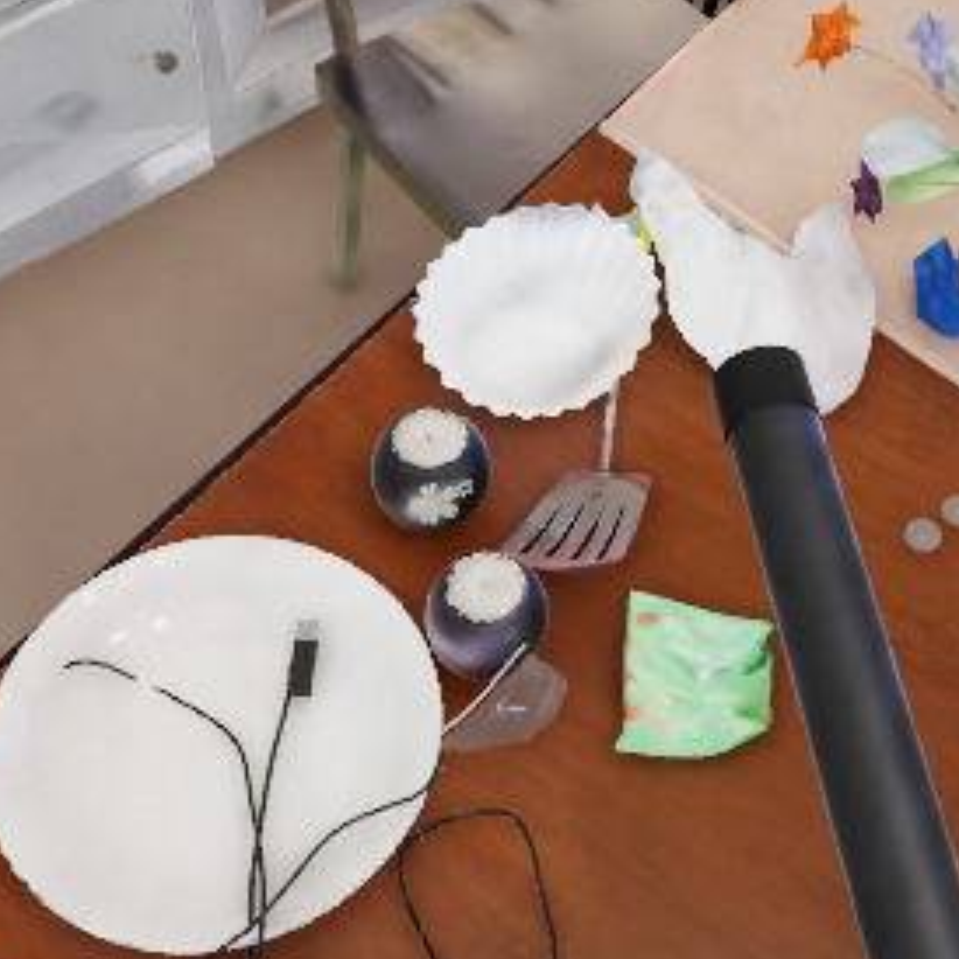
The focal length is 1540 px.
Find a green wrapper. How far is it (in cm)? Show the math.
Location: (677, 687)
Edge pixels: (623, 672), (769, 682)
Size in pixels = sqrt((769 - 623)^2 + (682 - 672)^2) = 146 px
Actual size ≈ 7.7 cm
Distance = focal length * actual size / size in pixels = 1540 * 7.7 / 146 = 81.2 cm
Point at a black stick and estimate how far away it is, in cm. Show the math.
Location: (904, 939)
Edge pixels: (826, 803), (927, 772)
Size in pixels = sqrt((927 - 826)^2 + (803 - 772)^2) = 106 px
Actual size ≈ 2.4 cm
Distance = focal length * actual size / size in pixels = 1540 * 2.4 / 106 = 34.9 cm
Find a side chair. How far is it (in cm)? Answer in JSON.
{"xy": [439, 106], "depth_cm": 161.8}
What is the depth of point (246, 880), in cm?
72.4
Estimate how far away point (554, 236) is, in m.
0.962
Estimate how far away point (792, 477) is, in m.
0.392
